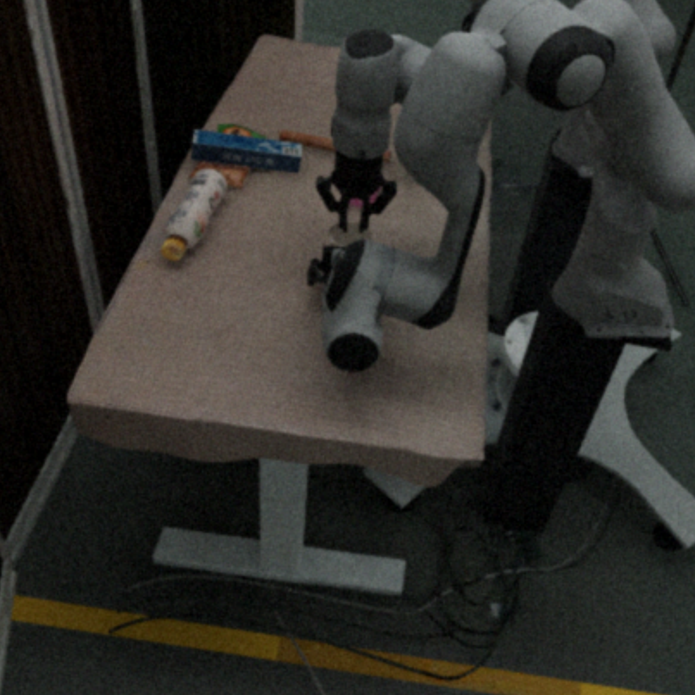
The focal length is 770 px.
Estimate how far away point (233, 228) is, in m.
1.420
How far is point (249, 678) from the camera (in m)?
1.458
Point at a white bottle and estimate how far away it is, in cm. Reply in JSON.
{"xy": [195, 223], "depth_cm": 133.4}
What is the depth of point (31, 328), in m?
1.504
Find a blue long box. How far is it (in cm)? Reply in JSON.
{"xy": [233, 154], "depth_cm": 152.5}
